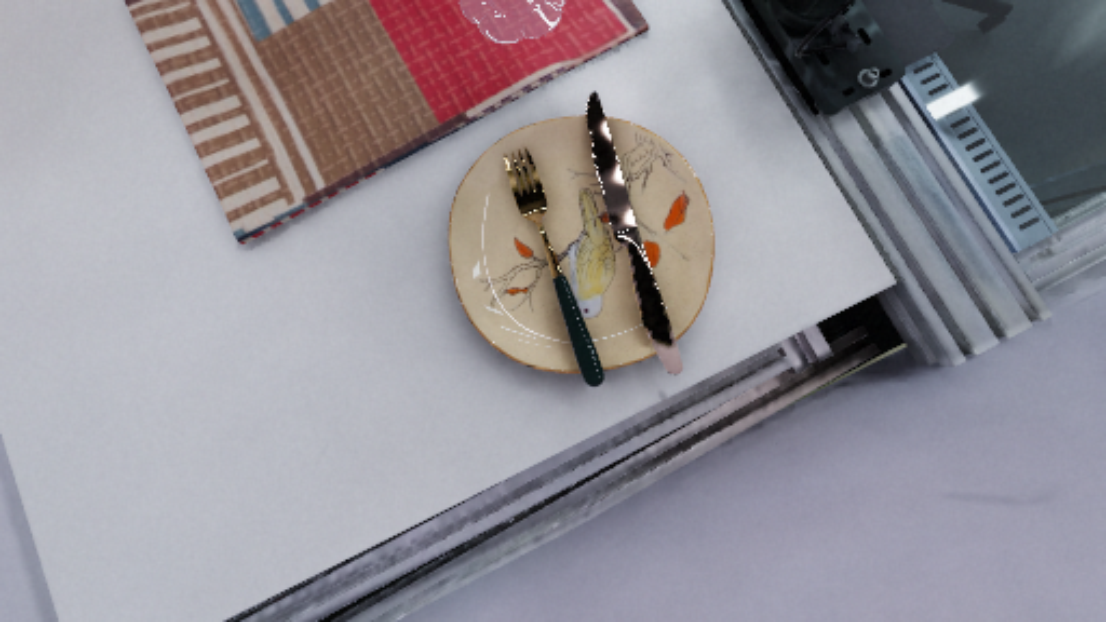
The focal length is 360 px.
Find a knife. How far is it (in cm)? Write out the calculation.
Location: (631, 238)
Opposite edges: (586, 104), (671, 373)
Size in the image = √((671 − 586)² + (373 − 104)²) = 282 px
Actual size ≈ 21.0 cm
Depth = focal length × actual size / size in the image = 360 × 21.0 / 282 = 26.8 cm
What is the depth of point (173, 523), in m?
0.280
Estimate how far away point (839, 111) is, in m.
0.291
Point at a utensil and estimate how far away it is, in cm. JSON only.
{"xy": [588, 357], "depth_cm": 24.8}
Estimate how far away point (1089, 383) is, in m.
0.203
